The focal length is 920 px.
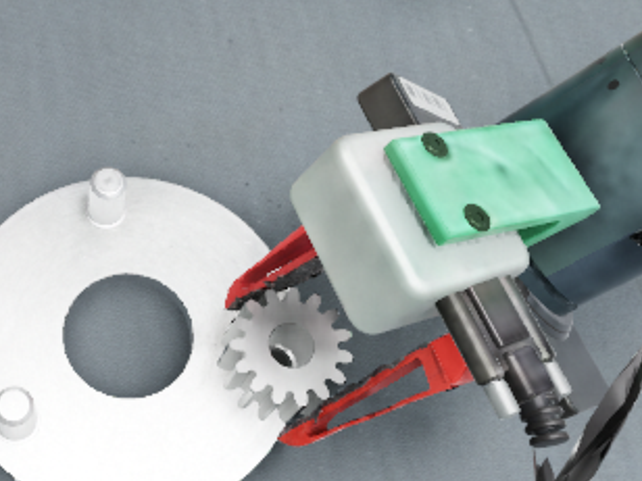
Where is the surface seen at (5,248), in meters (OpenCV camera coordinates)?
(-0.125, 0.003, 0.350)

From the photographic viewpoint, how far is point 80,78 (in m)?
0.398

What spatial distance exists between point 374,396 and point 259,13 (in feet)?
0.609

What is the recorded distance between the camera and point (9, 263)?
0.348 m

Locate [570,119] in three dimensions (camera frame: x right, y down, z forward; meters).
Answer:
(0.062, -0.031, 0.258)

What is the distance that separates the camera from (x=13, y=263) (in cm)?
34.8

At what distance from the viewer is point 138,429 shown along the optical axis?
0.336 metres

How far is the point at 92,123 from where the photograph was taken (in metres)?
0.391

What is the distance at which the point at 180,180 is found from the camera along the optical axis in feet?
1.281

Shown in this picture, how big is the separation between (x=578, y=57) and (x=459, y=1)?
6.1cm

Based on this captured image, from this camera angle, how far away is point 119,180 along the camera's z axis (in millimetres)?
346

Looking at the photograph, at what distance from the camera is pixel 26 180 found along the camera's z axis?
0.372m
